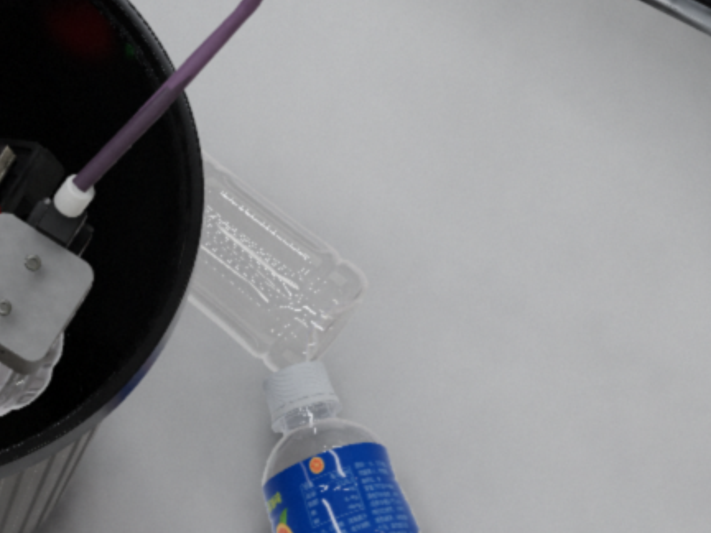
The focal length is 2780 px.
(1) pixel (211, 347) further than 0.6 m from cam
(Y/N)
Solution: Y
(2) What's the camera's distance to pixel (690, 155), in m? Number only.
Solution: 1.38
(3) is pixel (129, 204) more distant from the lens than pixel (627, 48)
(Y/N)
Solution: N
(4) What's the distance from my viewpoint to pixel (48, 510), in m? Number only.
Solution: 1.23
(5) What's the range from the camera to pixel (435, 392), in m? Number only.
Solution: 1.31
